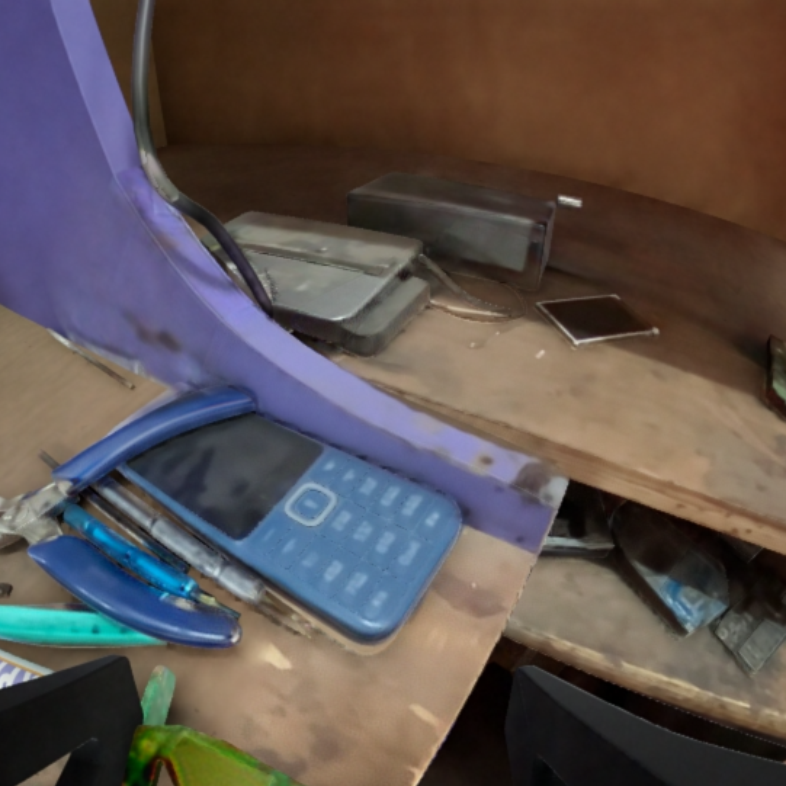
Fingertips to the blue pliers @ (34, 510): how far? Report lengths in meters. About 0.146 meters straight-line.
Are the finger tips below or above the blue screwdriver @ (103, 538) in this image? In the image, the finger tips are below the blue screwdriver @ (103, 538).
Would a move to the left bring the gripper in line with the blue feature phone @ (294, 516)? Yes.
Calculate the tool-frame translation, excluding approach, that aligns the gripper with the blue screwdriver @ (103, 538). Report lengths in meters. Shift 0.082 meters to the left and 0.012 meters down.
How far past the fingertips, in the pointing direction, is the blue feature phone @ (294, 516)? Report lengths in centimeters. Something like 8.9 centimeters.
